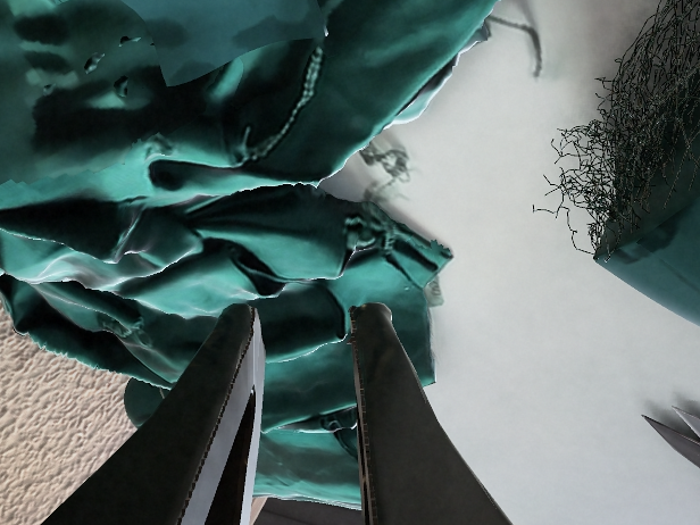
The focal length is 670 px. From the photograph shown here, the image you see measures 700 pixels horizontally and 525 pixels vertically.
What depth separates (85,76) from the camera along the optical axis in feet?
0.595

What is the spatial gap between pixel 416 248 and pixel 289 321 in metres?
0.070

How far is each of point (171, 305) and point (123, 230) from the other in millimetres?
98

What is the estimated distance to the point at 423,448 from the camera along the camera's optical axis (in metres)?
0.076

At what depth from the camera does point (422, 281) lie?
290mm

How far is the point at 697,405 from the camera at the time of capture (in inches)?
11.08

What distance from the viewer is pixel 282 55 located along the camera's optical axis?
199 mm

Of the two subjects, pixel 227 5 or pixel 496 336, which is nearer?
pixel 227 5

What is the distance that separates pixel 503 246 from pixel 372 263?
2.12 inches

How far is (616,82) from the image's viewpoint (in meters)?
0.195

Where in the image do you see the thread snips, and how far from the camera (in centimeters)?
(671, 435), 29.5 centimeters

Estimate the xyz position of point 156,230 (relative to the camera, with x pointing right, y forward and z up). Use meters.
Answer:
(-0.068, 0.235, 0.011)

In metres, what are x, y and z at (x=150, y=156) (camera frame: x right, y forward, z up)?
(-0.061, 0.204, 0.032)

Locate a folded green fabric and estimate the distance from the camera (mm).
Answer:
(671, 259), 164 mm

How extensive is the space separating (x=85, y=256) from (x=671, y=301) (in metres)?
0.194

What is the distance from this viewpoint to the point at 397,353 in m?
0.096

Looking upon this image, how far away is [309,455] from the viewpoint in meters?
0.369

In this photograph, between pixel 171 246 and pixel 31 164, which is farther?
pixel 171 246

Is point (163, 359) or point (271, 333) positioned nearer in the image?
point (271, 333)
